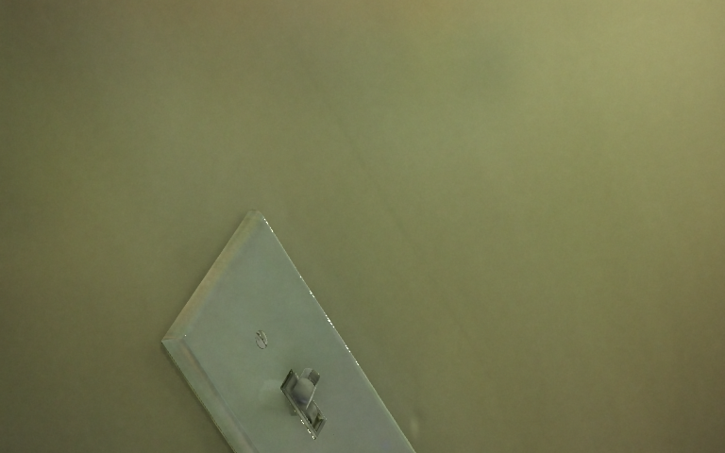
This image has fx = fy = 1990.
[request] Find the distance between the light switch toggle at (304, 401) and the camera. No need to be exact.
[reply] 71 centimetres
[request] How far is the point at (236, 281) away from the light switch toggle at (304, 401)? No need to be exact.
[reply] 5 centimetres
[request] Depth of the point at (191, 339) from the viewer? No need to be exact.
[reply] 67 centimetres
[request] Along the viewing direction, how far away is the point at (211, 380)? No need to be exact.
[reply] 67 centimetres
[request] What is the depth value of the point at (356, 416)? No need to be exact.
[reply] 74 centimetres
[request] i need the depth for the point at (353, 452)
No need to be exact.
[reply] 73 centimetres
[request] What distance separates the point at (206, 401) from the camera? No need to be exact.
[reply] 67 centimetres
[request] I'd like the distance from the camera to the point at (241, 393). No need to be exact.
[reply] 69 centimetres
